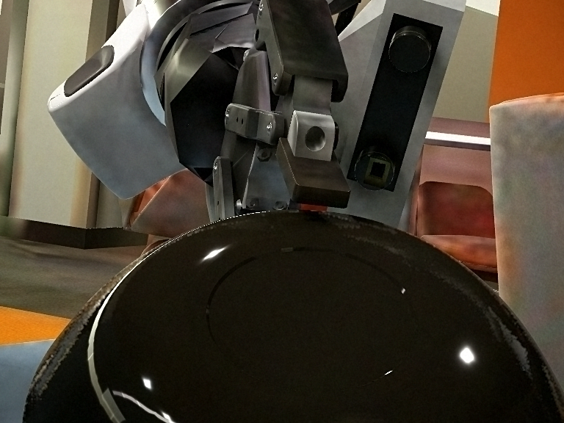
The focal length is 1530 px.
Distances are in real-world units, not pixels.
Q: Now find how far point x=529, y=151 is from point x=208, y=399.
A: around 1.7 metres
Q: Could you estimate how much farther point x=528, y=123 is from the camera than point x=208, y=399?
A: around 1.6 metres
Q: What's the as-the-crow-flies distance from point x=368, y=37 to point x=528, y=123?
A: around 1.4 metres
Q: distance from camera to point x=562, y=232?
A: around 2.1 metres
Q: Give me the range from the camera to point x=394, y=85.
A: around 0.7 metres
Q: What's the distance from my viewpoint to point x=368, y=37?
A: around 0.7 metres
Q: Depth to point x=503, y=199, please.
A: around 2.2 metres
